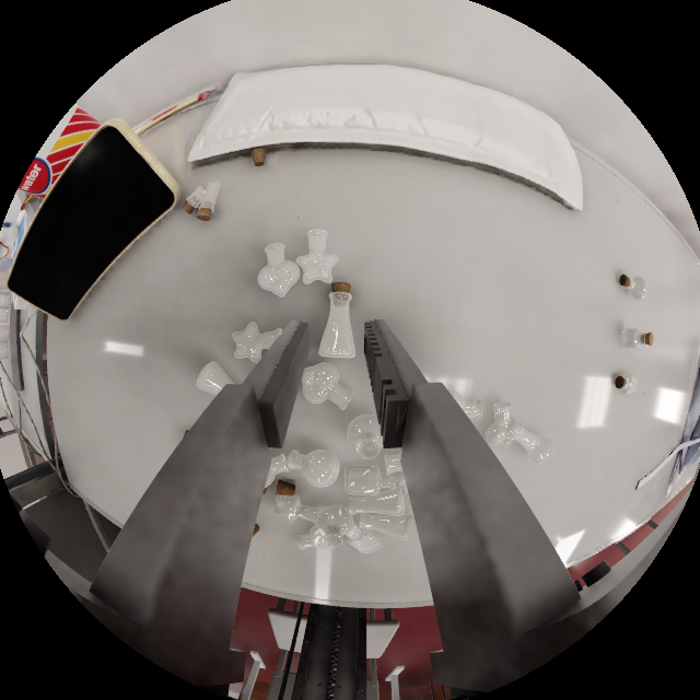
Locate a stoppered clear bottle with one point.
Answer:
[339,334]

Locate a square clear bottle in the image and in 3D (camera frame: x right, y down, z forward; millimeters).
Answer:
[363,485], at (7, 65, 112)

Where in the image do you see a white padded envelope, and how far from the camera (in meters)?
(488, 133), 0.092 meters

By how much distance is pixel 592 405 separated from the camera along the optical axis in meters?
0.114

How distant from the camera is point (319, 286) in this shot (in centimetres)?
11.7

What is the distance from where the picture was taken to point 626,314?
10.9 cm

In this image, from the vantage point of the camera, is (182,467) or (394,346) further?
(394,346)

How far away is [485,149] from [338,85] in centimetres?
9.2

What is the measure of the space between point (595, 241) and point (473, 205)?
10.7 cm

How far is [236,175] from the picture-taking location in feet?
0.379

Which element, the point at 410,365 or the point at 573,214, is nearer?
the point at 410,365

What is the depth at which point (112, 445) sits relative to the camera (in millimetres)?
129

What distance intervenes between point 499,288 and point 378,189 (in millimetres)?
81

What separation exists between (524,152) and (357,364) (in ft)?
0.530

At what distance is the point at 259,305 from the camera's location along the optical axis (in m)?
0.119

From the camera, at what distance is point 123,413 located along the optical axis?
12.6cm

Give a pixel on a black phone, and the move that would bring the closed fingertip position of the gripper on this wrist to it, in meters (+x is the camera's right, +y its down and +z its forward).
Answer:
[124, 177], offset (-0.122, -0.091, -0.018)

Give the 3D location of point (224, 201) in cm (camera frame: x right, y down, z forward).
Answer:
(-7.2, -8.5, 11.7)

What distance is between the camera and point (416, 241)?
0.375 feet

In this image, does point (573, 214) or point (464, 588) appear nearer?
point (464, 588)

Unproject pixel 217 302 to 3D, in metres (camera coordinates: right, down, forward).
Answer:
(-0.070, -0.025, 0.119)

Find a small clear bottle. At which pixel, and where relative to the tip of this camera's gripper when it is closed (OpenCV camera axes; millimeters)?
[323,261], offset (-7, -33, 10)
